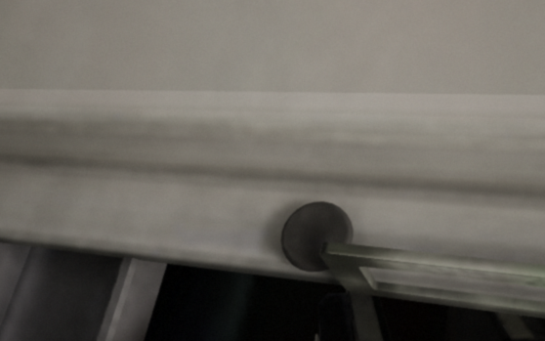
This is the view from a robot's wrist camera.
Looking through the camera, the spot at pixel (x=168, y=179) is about 15.4 cm away.
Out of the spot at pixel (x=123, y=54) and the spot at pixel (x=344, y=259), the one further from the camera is the spot at pixel (x=123, y=54).
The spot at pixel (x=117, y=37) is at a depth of 15.1 cm.
